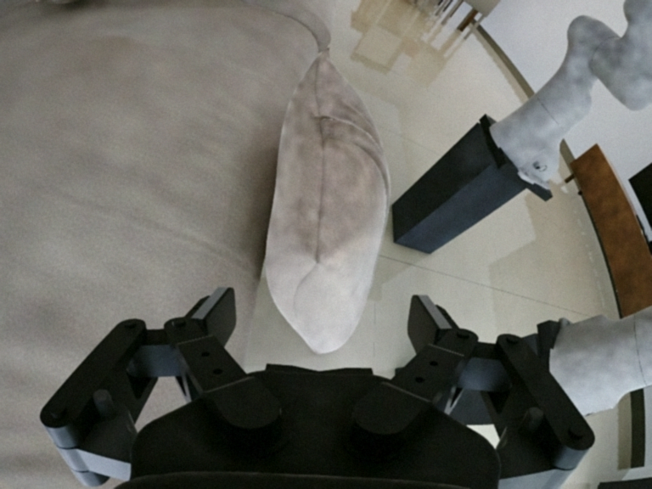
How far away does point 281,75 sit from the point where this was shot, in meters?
0.437
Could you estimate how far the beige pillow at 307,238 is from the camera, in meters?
0.192
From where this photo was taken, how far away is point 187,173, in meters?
0.285
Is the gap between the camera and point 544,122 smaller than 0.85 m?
Yes.
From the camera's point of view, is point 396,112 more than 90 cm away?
Yes.
